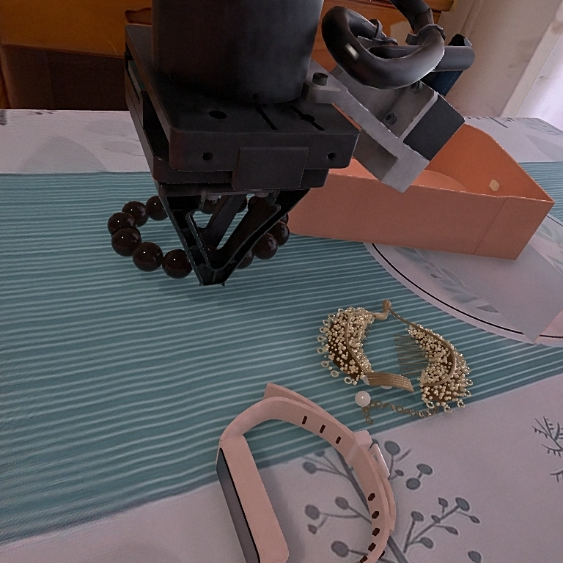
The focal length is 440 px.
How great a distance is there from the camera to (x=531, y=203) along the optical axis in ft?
0.98

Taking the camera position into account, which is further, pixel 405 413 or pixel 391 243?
pixel 391 243

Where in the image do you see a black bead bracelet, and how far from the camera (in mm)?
(139, 213), 248 mm

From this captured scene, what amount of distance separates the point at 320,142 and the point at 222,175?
4.0cm

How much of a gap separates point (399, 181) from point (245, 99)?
102 mm

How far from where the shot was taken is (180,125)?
0.409ft

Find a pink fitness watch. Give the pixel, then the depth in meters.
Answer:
(244,471), 0.153 meters

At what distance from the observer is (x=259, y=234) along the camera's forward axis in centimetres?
20.6

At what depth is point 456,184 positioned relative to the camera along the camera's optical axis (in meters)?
0.41

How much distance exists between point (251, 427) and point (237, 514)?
0.140 feet

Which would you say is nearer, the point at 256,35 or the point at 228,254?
the point at 256,35

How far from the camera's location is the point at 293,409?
7.42 inches

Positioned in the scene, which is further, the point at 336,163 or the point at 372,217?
the point at 372,217

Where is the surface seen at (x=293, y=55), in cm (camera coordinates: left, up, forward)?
(-0.4, 7.4, 14.4)

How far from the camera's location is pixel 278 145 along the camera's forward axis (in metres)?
0.14

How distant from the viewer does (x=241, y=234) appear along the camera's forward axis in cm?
20.6

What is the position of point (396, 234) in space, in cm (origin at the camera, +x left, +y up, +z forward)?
(-8.1, 3.3, 31.0)

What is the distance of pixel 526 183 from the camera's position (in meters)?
0.33

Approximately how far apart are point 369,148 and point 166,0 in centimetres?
11.1

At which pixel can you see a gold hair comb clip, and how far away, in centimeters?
[347, 344], 21.4 centimeters
